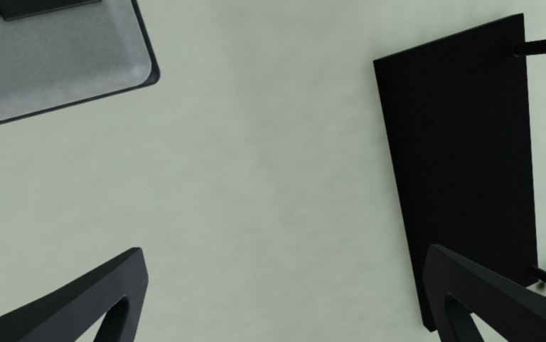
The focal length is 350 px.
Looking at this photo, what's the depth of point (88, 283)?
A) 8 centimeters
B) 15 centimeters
A) 8 centimeters
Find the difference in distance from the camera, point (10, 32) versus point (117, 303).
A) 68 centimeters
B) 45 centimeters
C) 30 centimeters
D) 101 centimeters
B) 45 centimeters
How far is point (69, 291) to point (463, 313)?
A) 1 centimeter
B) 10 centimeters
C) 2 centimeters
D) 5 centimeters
B) 10 centimeters
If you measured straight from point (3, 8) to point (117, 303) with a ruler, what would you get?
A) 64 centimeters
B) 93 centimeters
A) 64 centimeters
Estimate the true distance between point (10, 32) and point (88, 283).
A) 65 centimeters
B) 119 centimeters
A) 65 centimeters
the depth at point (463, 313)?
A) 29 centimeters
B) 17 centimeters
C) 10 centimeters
C) 10 centimeters
